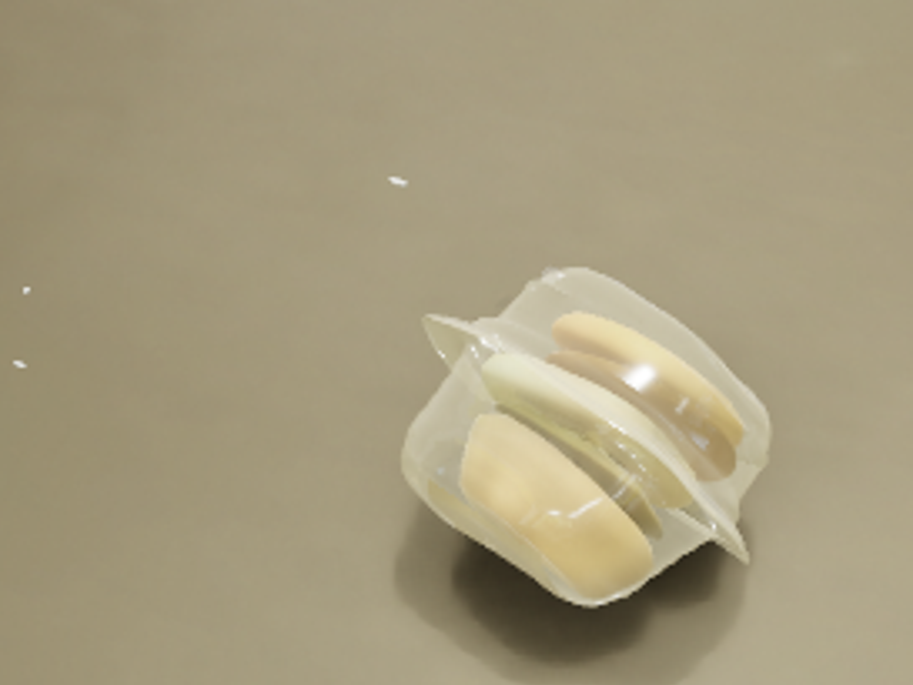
**How wide must the gripper open to fit around the clear plastic package located at <637, 436>? Round it.**
About 3 centimetres across.

